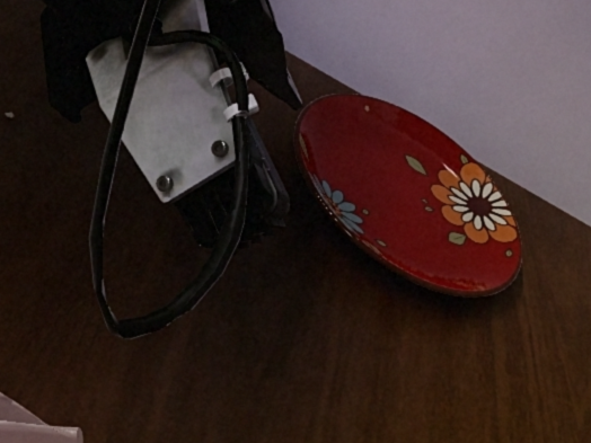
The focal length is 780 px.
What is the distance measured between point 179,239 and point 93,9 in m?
0.13

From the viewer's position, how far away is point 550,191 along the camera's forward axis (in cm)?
66.1

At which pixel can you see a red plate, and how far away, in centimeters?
(367, 145), 49.5 centimeters

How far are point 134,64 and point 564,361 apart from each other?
356 mm

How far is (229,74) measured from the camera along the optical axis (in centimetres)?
26.1

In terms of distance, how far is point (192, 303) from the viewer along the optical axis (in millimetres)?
254

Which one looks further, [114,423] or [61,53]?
[61,53]

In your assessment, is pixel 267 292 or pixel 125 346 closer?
pixel 125 346

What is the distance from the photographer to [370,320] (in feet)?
1.31

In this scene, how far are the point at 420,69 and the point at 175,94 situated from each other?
14.88 inches

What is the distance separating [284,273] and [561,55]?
31.9 cm

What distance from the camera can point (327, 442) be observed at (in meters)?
0.34

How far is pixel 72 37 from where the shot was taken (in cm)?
31.9

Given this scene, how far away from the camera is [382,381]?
1.232ft

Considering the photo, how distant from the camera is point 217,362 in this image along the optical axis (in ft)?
1.10

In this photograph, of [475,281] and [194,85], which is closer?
[194,85]

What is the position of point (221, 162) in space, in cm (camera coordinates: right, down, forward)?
(-2.5, -2.0, 26.2)

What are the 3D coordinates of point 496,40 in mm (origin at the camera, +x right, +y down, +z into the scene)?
(151, -137, 586)
